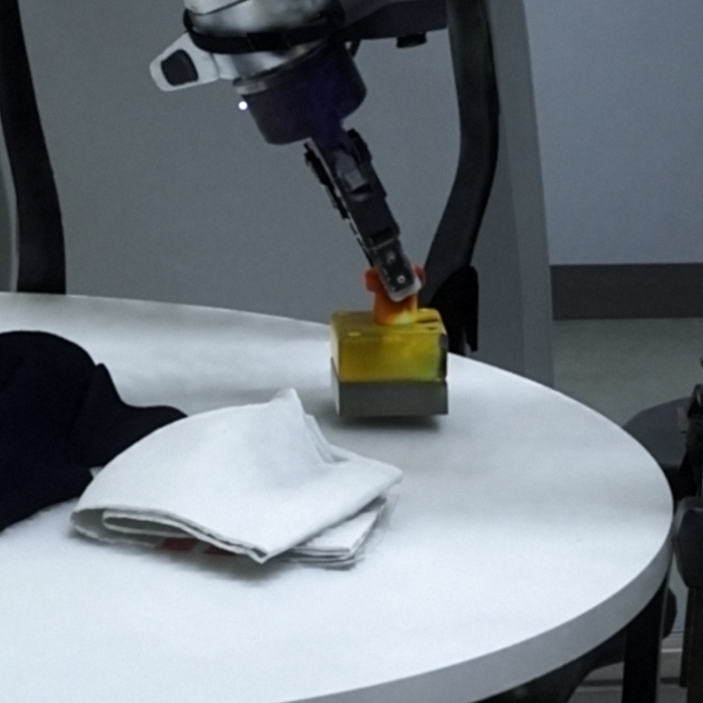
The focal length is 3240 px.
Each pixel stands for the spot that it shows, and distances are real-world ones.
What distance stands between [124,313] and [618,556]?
2.068 feet

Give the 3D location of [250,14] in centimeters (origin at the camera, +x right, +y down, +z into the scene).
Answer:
(-6.3, -21.0, 201.1)

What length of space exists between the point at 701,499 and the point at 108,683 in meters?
0.44

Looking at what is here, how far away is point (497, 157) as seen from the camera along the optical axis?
2299 millimetres

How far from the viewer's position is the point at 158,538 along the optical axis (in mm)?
1854

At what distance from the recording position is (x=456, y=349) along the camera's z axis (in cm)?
234.2

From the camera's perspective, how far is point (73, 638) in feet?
5.55

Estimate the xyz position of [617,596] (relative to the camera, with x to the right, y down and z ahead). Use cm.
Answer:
(14.7, 13.5, 180.1)

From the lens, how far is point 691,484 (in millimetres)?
2466

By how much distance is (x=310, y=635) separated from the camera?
171.1 cm

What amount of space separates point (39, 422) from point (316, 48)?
11.77 inches

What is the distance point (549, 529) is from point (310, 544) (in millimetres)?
162

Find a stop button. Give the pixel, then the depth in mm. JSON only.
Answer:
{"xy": [402, 377], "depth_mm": 2088}

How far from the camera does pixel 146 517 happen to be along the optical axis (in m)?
1.83

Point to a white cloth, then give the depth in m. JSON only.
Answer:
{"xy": [315, 500], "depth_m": 1.856}

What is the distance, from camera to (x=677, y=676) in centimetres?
381.4
